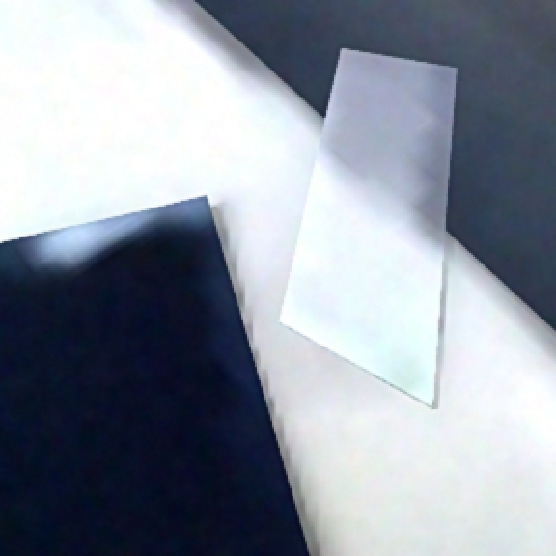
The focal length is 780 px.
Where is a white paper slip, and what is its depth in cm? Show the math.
Pixel: (398, 224)
Edge pixels: (301, 222), (443, 232)
Span in the image = √((443 - 301)² + (232 - 222)²) = 142 px
Actual span ≈ 2.5 cm
Depth = focal length · actual span / span in the image = 780 · 2.5 / 142 = 13.7 cm
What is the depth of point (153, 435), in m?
0.125
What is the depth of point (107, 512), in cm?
11.9
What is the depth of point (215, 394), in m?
0.128
